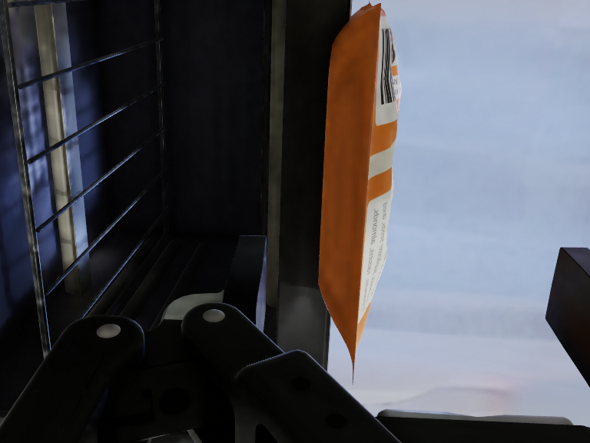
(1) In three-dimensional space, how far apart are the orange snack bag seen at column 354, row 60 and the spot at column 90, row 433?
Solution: ~13.3 centimetres
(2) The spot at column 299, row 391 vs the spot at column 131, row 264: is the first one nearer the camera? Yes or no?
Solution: yes
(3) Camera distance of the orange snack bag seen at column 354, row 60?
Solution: ~18.9 centimetres
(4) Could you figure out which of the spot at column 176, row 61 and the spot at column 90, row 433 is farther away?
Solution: the spot at column 176, row 61
